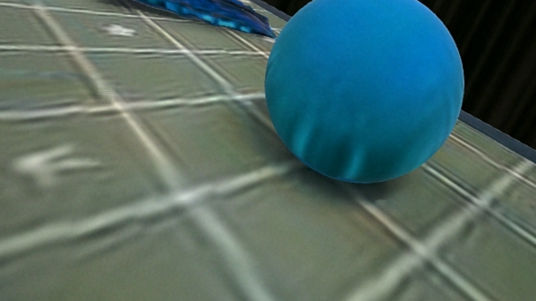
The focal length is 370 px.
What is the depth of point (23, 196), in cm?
8.1
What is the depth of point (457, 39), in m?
0.616
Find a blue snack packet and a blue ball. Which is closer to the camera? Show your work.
Blue snack packet: pixel (232, 18), depth ≈ 24.4 cm
Blue ball: pixel (356, 93), depth ≈ 9.7 cm
Depths: 9.7 < 24.4
Answer: blue ball
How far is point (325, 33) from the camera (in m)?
0.102
